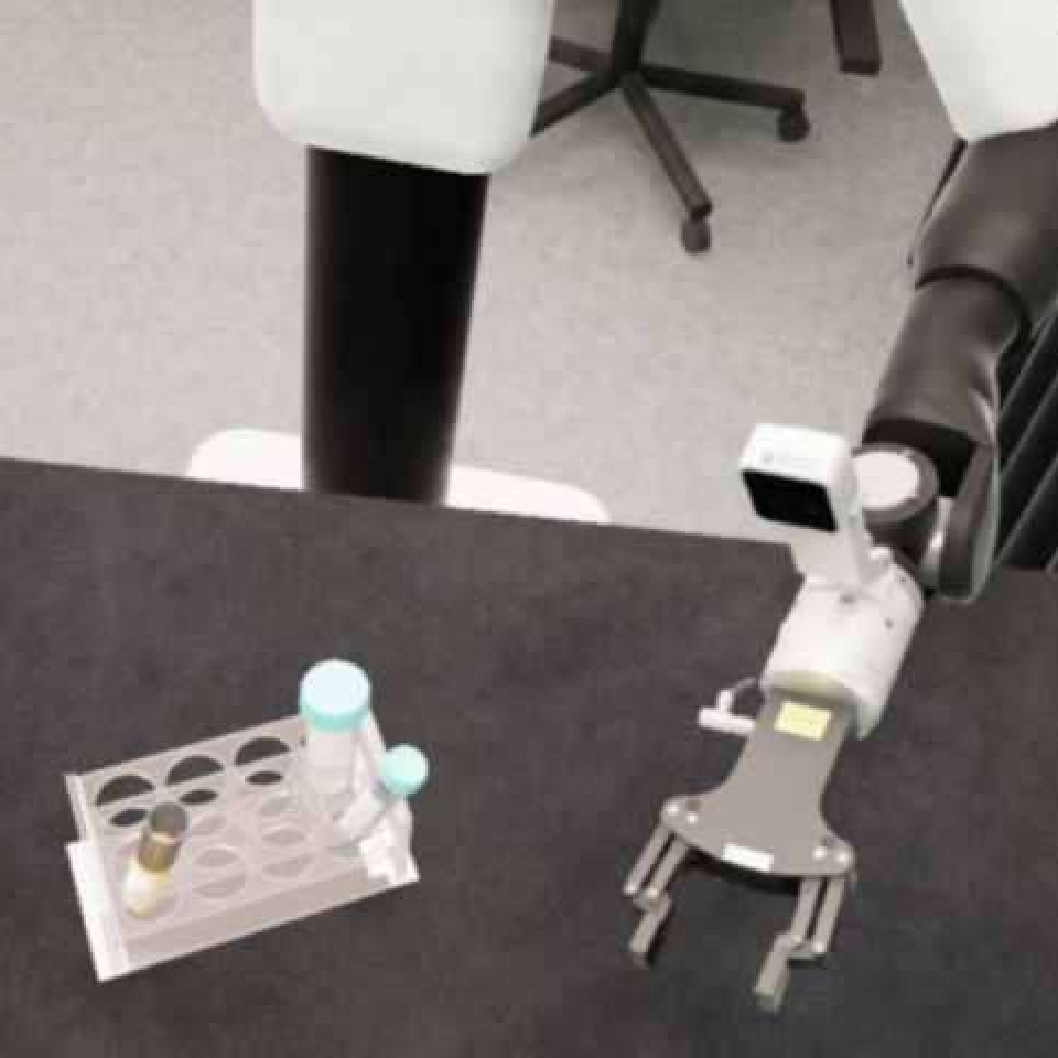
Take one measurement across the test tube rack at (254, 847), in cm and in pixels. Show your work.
True span ≈ 10.3 cm
Opposite edges: (214, 738), (263, 930)
Span in pixels = sqrt((263 - 214)^2 + (930 - 738)^2) = 198 px
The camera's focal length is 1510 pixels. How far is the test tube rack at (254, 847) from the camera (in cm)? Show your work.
Depth = focal length * true span / span in pixels = 1510 * 10.3 / 198 = 78.6 cm
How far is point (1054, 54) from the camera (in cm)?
88.9
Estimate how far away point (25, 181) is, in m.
2.290
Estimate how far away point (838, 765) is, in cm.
69.6
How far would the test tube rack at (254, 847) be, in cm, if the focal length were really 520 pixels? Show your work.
Depth = focal length * true span / span in pixels = 520 * 10.3 / 198 = 27.1 cm
